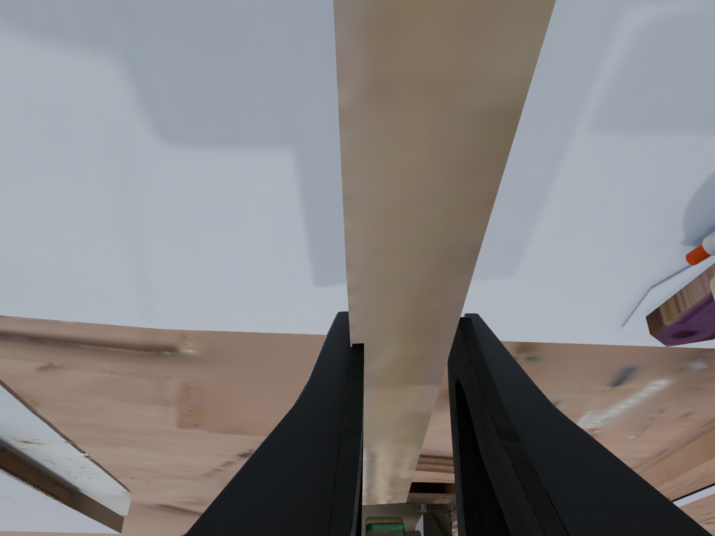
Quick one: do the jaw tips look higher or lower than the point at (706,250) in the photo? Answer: The jaw tips are lower in the photo.
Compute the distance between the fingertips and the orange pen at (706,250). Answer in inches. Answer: 6.6 inches from the fingertips.
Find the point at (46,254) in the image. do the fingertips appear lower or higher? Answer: In the image, the fingertips appear lower than the point at (46,254).
